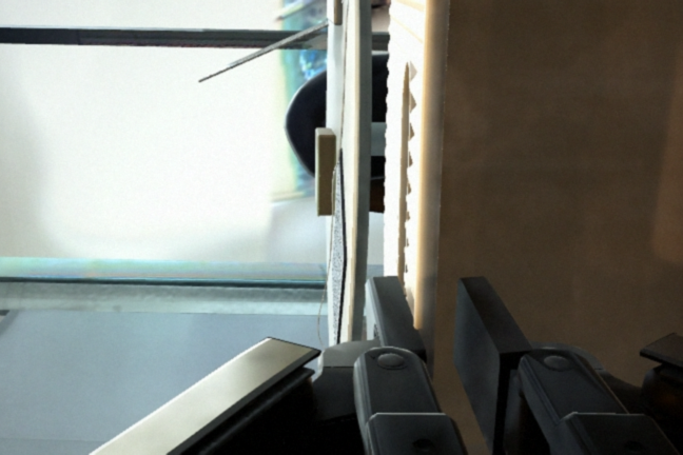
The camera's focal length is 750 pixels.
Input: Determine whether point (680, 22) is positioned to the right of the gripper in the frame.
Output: yes
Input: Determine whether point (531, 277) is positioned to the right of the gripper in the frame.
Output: yes
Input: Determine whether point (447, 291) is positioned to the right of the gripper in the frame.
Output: yes
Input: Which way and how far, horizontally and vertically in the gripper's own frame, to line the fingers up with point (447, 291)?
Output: Right: 3.1 centimetres, down: 4.9 centimetres.
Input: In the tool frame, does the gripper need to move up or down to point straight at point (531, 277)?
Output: Down.
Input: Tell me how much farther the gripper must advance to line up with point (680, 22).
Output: Approx. 12.8 centimetres.
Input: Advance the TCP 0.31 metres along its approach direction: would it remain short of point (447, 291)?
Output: no
